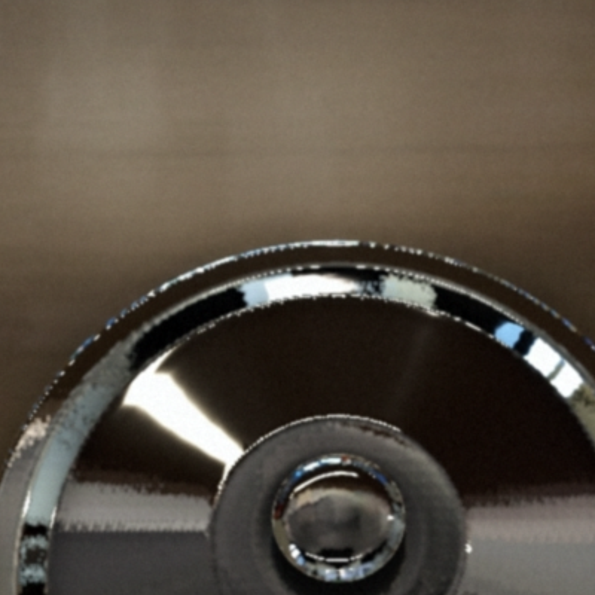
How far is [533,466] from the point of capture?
0.15 metres

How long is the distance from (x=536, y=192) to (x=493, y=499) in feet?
0.19

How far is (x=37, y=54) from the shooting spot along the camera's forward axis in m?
0.20

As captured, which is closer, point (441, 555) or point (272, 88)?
point (441, 555)

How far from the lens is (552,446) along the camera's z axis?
0.16 m

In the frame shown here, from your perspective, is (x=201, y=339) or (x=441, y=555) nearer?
(x=441, y=555)

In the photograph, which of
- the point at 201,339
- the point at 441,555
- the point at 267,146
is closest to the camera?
the point at 441,555

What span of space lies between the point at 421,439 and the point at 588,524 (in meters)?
0.03

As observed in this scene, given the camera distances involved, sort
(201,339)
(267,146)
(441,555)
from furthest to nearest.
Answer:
1. (267,146)
2. (201,339)
3. (441,555)

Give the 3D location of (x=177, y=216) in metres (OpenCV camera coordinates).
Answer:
(-0.020, -0.013, 0.183)

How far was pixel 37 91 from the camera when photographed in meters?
0.20

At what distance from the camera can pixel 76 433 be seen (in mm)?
160

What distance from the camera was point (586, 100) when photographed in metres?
0.19

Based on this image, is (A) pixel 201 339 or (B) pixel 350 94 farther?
(B) pixel 350 94

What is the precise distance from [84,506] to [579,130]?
0.344 ft

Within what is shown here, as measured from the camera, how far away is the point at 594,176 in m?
0.18

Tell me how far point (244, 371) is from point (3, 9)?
0.09m

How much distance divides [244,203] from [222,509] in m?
0.06

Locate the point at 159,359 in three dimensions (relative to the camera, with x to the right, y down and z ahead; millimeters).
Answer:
(-21, 9, 168)

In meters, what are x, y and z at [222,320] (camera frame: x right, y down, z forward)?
(-0.012, 0.004, 0.171)

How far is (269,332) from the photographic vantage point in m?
0.17

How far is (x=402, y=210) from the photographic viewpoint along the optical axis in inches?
7.16

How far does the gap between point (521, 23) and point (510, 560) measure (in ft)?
0.34
